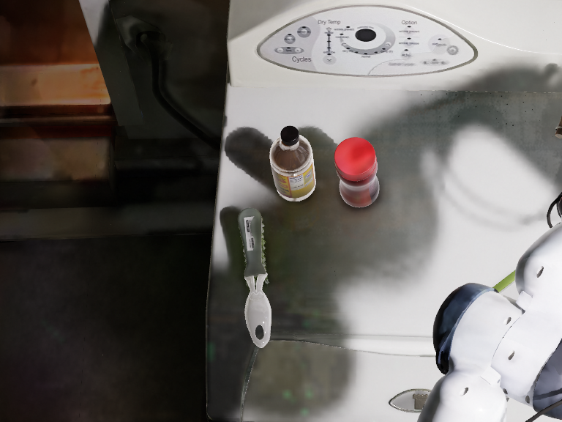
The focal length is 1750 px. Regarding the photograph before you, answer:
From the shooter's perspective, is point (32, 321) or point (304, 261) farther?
point (32, 321)

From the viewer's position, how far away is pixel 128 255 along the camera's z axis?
3.802 m

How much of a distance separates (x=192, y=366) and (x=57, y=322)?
12.29 inches

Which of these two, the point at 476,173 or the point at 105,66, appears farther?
the point at 105,66

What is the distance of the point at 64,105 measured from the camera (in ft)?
12.322

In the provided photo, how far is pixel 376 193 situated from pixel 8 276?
1.271 m

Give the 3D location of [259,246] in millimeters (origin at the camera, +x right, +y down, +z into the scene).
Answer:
(-34, 56, 2733)

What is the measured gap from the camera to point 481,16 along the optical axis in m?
2.828

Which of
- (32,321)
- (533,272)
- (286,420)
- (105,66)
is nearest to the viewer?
(533,272)

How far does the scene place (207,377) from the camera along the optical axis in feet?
9.023

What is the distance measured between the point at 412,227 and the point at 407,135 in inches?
6.43

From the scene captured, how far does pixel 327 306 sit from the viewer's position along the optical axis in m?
2.736

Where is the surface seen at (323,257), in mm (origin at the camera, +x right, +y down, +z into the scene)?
(67, 74, 2773)

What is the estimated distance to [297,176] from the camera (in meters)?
2.721

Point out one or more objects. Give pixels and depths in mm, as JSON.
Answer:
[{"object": "clear bottle", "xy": [291, 184], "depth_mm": 2749}, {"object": "jar", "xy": [361, 189], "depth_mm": 2745}]

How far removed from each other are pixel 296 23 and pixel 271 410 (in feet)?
2.045

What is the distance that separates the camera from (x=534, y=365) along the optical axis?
6.848ft

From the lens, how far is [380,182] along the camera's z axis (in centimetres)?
281.9
